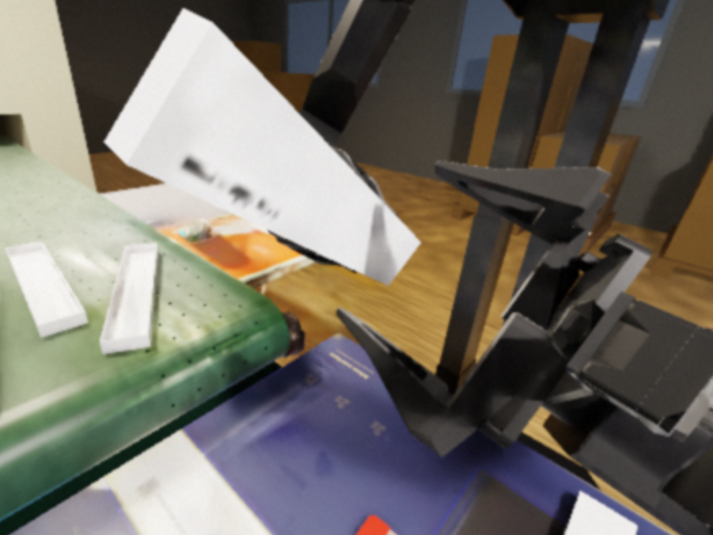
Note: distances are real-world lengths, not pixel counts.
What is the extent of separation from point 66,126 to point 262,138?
6.008ft

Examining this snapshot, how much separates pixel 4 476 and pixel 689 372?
1.647ft

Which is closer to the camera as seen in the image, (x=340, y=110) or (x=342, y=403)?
(x=342, y=403)

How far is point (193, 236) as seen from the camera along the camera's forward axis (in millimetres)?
859

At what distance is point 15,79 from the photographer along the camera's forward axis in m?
1.305

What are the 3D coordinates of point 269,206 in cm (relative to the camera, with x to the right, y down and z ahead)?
(-4.6, -3.1, 19.2)

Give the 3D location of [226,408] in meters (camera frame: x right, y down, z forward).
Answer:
(-0.193, 0.202, 0.538)

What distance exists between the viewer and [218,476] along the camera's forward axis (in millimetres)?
445

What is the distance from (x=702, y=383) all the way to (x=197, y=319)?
53.4 cm

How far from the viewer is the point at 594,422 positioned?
167 mm

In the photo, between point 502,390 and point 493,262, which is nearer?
point 502,390

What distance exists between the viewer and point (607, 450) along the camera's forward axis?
0.533ft

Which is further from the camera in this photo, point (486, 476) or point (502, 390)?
point (486, 476)

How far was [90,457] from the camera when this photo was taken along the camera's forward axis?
39.0 cm

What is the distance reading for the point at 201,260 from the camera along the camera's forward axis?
0.690 metres

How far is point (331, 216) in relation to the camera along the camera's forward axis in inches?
9.48

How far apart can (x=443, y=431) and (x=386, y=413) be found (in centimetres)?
41.9

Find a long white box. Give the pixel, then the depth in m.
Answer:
[188, 133], 0.135 m
